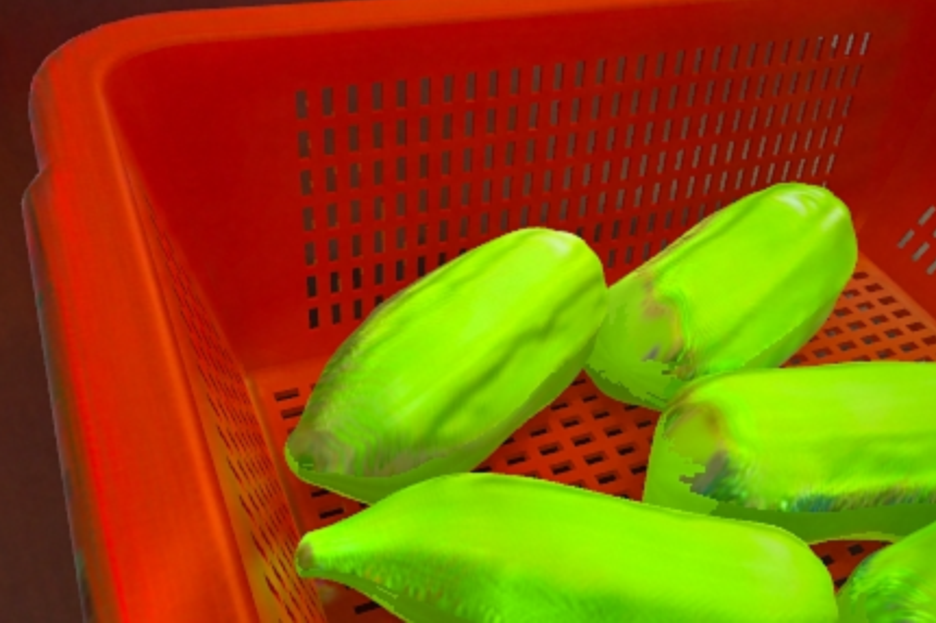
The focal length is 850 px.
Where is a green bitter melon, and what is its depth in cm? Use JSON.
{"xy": [419, 421], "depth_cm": 21.1}
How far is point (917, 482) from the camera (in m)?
0.22
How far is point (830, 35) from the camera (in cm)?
29.7
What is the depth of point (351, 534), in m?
0.18
